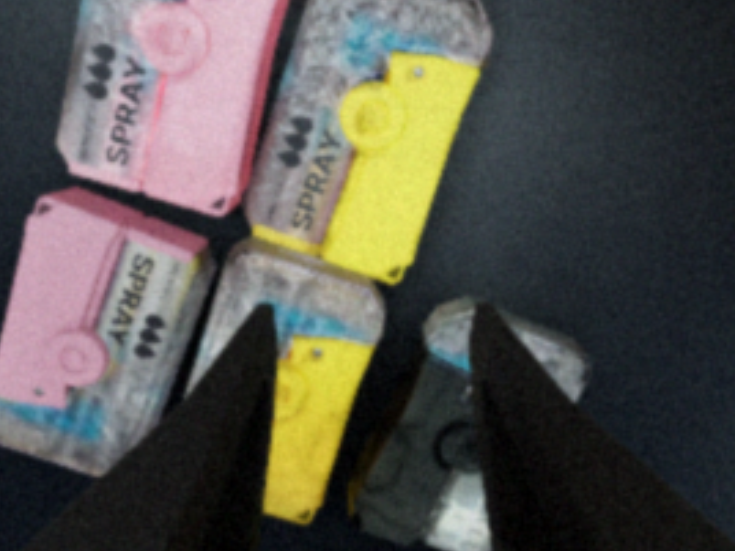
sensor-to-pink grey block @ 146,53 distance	166 mm
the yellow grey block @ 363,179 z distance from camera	180 mm
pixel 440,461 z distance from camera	208 mm
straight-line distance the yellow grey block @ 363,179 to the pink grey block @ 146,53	73 mm
